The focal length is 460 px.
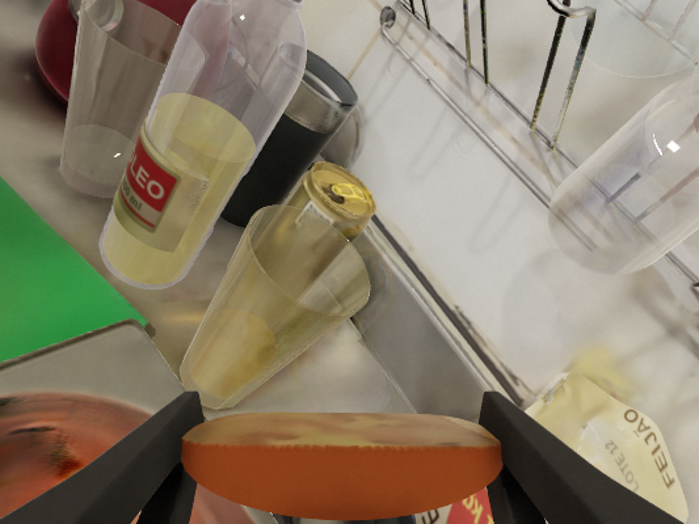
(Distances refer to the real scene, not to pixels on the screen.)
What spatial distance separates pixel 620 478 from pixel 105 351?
32.8 cm

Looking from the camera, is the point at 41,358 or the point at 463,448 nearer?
the point at 463,448

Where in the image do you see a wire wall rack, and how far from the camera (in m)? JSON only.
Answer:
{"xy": [563, 9], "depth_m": 0.196}

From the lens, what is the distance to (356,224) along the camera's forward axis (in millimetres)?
314

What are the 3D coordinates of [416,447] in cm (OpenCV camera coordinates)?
(1.3, 3.5, 8.8)

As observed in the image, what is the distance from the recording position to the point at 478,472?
8.9cm

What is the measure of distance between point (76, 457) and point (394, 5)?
1.394ft

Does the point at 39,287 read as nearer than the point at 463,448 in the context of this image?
No

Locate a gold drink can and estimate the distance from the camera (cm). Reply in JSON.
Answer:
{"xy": [348, 191], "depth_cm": 32.5}

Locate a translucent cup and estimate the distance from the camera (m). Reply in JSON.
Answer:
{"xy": [299, 280], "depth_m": 0.325}

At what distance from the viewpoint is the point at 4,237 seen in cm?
30.4

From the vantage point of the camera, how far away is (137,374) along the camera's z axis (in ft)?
0.712

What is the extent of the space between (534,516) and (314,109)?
0.354 meters

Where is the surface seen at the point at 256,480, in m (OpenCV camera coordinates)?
(-0.018, 0.041, 0.087)

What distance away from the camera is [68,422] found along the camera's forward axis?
0.206 meters

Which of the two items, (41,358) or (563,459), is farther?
(41,358)

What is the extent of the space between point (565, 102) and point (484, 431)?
255 mm

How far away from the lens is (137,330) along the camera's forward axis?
0.232 m

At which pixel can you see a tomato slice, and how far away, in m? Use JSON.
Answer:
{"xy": [272, 468], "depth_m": 0.087}

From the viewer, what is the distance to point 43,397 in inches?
7.48

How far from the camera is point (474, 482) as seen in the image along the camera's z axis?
0.088 metres
